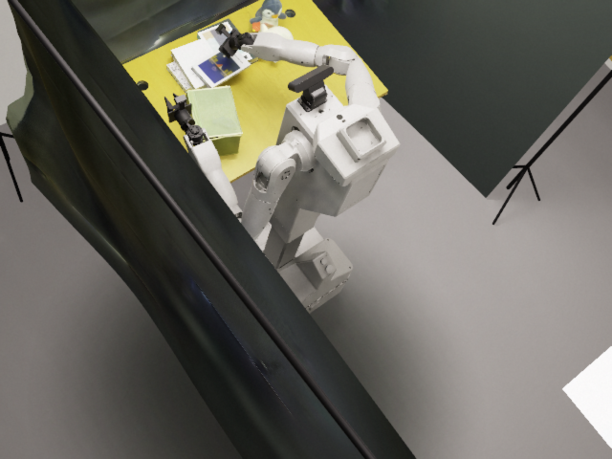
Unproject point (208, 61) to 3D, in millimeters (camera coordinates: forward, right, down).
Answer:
(3507, -456, -789)

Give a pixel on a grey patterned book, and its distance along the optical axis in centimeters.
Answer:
(179, 80), 351.6 centimeters

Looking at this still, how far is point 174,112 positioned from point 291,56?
576 millimetres

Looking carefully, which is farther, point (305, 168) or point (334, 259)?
point (334, 259)

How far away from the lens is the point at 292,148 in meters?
2.69

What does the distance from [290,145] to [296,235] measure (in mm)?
800

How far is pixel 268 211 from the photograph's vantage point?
2.81 meters

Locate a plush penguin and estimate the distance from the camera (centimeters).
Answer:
[269,11], 358.1 centimeters

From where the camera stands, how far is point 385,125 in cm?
263.2

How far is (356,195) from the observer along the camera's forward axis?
278.7cm

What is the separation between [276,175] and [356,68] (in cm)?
67.8

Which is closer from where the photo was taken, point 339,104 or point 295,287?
point 339,104

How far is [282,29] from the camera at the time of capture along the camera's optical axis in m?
3.65

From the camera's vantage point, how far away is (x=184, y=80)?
11.552ft

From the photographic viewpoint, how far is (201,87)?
137.63 inches

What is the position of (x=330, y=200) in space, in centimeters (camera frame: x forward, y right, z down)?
(279.6, 9.1, -10.9)

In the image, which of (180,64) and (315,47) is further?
(180,64)

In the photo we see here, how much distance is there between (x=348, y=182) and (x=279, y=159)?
0.26 meters

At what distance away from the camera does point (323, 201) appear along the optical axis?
284.7 cm
